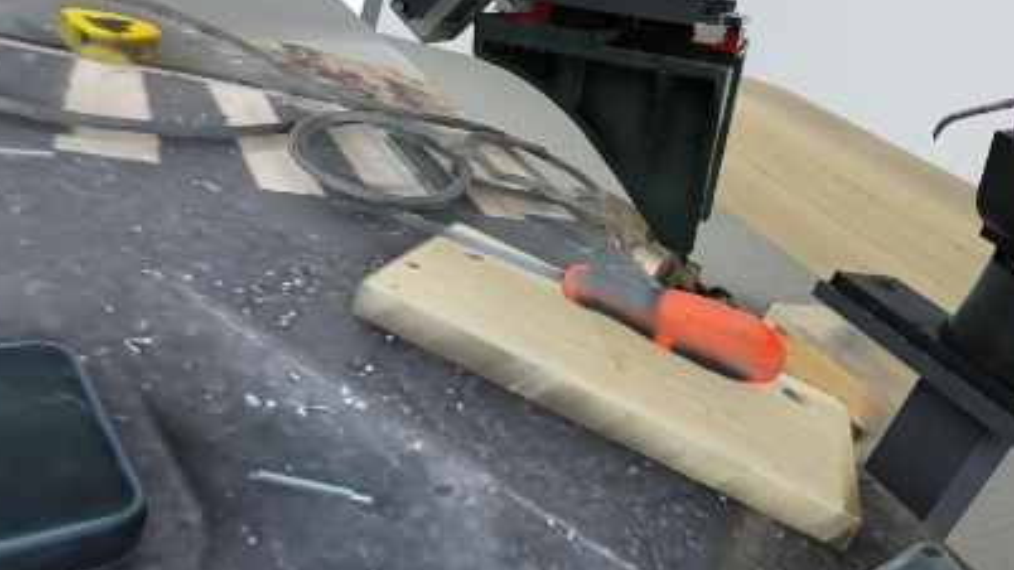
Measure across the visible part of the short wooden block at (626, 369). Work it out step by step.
Physical size ~ 21.9 cm
Endpoints: (396, 258), (857, 482)
Size in pixels = sqrt((857 - 396)**2 + (482 - 258)**2) = 513 px
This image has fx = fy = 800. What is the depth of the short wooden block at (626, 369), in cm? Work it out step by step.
Depth = focal length * physical size / size in pixels = 800 * 21.9 / 513 = 34.2 cm
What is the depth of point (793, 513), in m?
0.31
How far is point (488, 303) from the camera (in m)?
0.35
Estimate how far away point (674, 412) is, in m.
0.33
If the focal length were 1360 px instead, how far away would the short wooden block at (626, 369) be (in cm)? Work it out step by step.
Depth = focal length * physical size / size in pixels = 1360 * 21.9 / 513 = 58.1 cm
